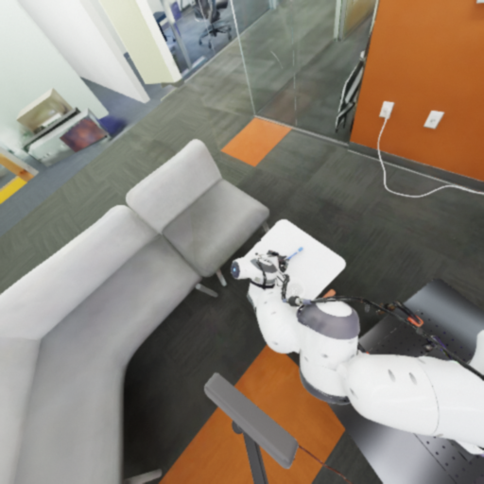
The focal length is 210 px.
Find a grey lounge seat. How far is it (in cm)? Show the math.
Position in the image: (212, 236)
Edge pixels: (158, 167), (239, 247)
Span in the image = √((239 - 158)² + (247 - 167)²) = 114 px
Physical span ≈ 75.8 cm
Depth = focal length · physical span / span in the image = 210 · 75.8 / 114 = 139.6 cm
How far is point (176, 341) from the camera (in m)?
1.671
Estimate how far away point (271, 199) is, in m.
2.055
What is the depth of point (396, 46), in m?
1.306
